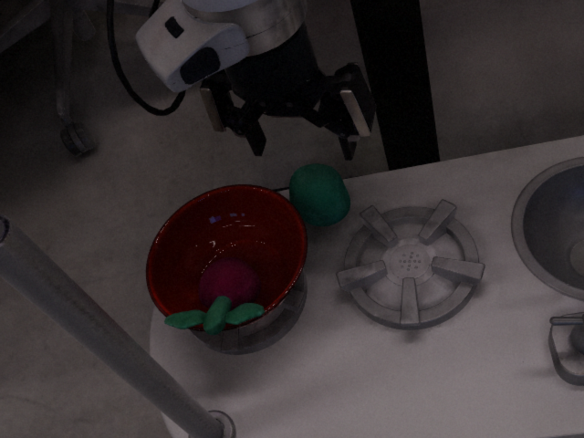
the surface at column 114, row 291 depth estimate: 131.3 centimetres
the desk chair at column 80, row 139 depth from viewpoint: 149.5 centimetres
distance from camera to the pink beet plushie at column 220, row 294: 62.9 centimetres
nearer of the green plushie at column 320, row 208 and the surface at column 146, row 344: The green plushie at column 320, row 208
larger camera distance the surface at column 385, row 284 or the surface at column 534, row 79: The surface at column 534, row 79
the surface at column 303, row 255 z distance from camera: 63.5 centimetres
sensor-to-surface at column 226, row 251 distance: 72.3 centimetres
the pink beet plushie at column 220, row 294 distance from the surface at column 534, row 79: 94.0 centimetres
